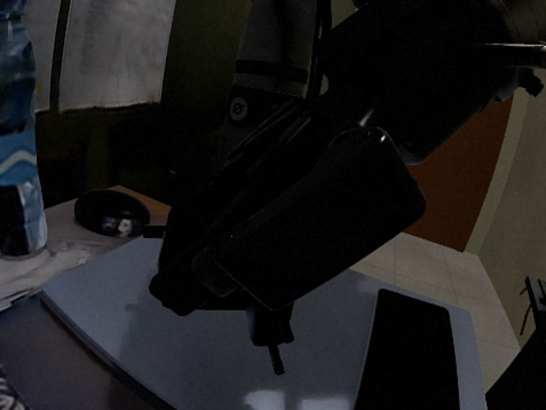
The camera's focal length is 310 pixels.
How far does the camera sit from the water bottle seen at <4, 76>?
About 0.154 m.

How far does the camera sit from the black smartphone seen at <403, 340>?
About 0.202 m.

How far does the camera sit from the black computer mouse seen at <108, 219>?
About 0.285 m.

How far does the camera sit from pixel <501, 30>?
About 0.088 m.

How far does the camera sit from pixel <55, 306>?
About 0.171 m.

